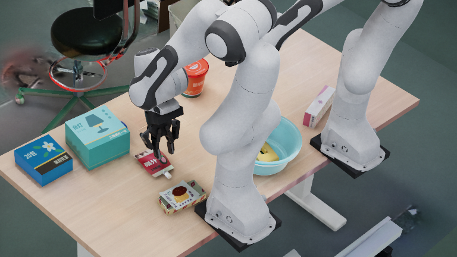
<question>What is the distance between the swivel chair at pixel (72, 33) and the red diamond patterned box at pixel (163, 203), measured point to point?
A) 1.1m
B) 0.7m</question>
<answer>A)</answer>
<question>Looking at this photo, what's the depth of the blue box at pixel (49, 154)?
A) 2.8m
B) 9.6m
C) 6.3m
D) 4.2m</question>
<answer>A)</answer>
